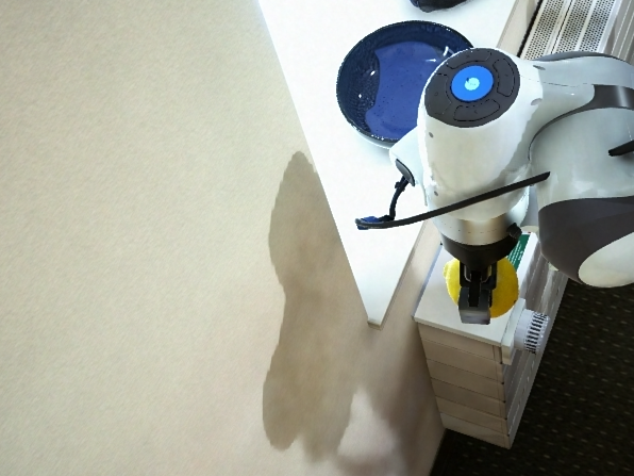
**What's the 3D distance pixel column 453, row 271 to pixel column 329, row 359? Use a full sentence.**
In the real scene, pixel column 453, row 271 and pixel column 329, row 359 are separated by 0.18 meters, point to point.

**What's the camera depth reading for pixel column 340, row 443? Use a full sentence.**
Seen from the camera, pixel column 340, row 443 lies at a depth of 1.23 meters.

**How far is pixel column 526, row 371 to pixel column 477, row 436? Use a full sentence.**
The straight-line distance between pixel column 526, row 371 and pixel column 477, row 436 is 0.15 meters.

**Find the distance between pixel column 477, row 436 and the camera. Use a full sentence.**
The distance between the lens and pixel column 477, row 436 is 1.72 meters.

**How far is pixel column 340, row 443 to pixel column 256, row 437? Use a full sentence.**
The distance of pixel column 340, row 443 from pixel column 256, row 437 is about 0.28 meters.

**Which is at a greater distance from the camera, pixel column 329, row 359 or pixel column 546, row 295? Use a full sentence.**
Of pixel column 329, row 359 and pixel column 546, row 295, the one sitting further away is pixel column 546, row 295.

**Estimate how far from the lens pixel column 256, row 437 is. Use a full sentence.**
Along the camera's viewing axis, pixel column 256, row 437 is 0.97 meters out.

